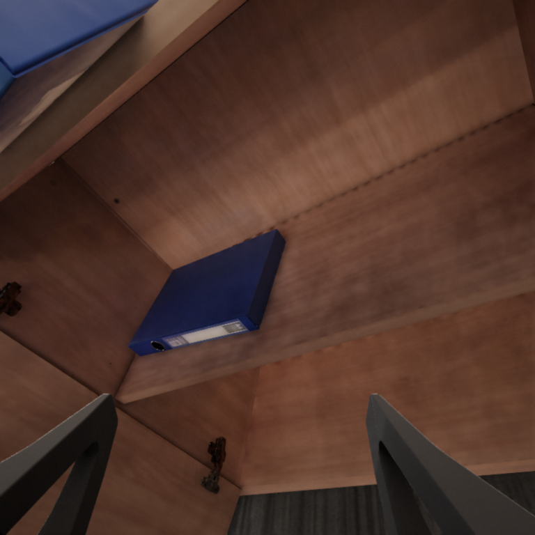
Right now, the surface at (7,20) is 22.3 centimeters from the gripper tips.
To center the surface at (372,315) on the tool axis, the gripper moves 15.2 centimeters right and 17.9 centimeters down.
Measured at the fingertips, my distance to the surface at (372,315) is 40.3 centimeters.
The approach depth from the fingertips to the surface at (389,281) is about 37.1 centimeters.
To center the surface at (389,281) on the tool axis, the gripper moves 18.5 centimeters right and 15.0 centimeters down.
